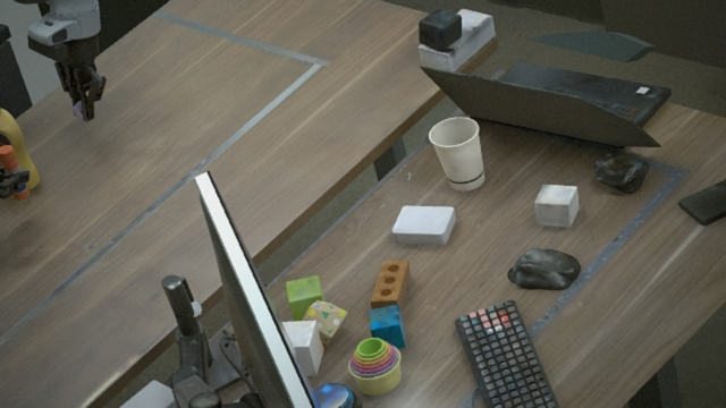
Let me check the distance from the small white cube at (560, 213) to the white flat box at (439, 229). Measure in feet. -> 0.7 ft
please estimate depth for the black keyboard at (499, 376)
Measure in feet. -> 10.8 ft
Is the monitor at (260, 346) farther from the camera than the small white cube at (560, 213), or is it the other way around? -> the small white cube
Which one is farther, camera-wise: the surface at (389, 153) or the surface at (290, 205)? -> the surface at (389, 153)
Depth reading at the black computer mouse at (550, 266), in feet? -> 11.4 ft
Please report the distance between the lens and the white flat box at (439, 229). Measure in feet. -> 11.8 ft
